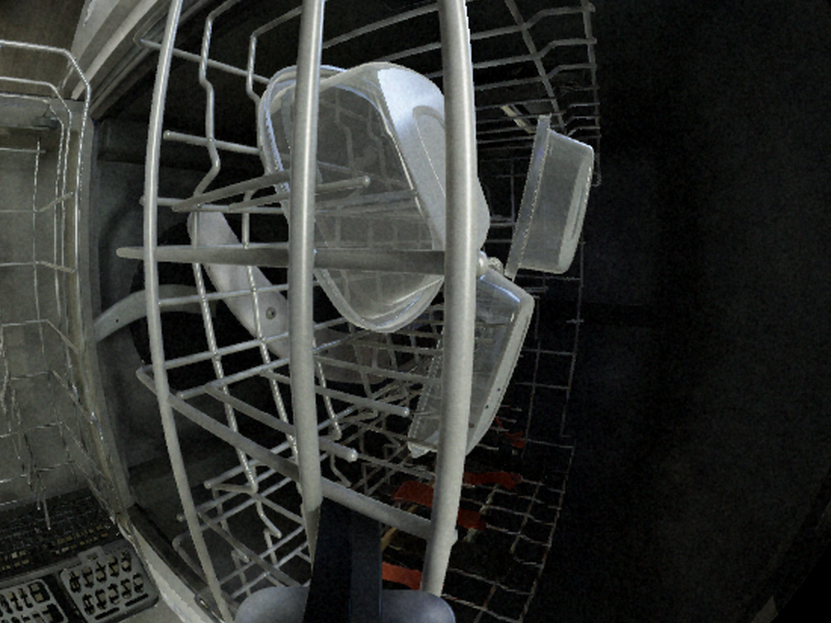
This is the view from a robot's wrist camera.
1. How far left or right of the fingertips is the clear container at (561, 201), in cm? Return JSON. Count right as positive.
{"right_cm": 17.6}
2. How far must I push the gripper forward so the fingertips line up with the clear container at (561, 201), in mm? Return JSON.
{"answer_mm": 229}
